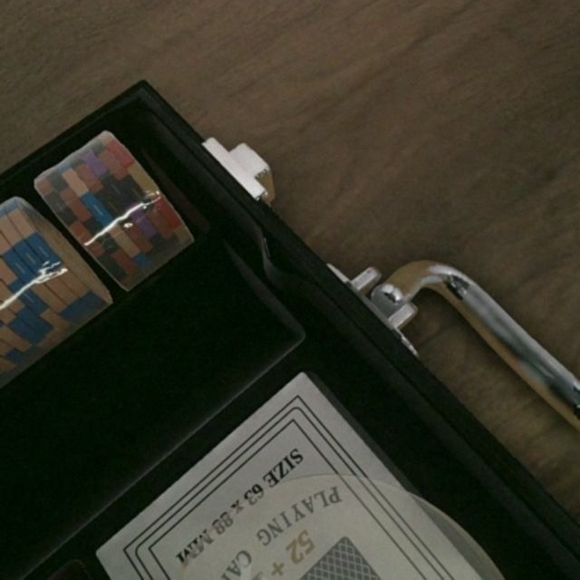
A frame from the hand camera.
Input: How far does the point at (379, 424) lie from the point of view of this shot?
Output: 4.6 inches
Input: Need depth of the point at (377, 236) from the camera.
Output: 6.4 inches
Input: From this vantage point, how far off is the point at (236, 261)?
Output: 5.6 inches
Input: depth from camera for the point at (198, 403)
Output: 5.4 inches
